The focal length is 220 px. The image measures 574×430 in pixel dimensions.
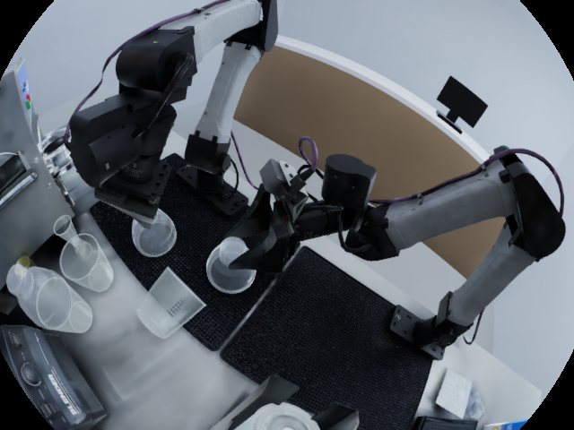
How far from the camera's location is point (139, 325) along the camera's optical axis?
29.4 centimetres

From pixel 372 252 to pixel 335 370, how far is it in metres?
0.244

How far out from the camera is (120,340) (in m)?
0.262

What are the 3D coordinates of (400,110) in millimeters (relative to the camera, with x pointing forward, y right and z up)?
(1323, 830, 764)

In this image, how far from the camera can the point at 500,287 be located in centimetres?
19.9

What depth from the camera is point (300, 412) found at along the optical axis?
187 millimetres

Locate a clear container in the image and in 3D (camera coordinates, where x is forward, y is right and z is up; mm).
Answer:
[56, 302], at (160, -319, -121)

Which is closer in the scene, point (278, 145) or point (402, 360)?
point (402, 360)

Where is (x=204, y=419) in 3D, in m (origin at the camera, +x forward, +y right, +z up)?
(0.227, -0.135, -0.337)

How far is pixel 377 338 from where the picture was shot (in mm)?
387

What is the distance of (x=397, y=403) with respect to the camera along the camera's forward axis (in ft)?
0.971

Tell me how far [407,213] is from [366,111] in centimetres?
153.0

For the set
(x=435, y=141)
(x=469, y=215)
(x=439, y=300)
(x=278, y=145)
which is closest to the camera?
(x=469, y=215)

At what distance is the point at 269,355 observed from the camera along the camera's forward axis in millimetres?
326

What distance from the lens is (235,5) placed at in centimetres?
19.9

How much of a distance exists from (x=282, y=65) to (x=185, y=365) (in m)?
2.030

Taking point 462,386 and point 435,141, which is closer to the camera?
point 462,386

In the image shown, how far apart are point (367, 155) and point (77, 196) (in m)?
1.848
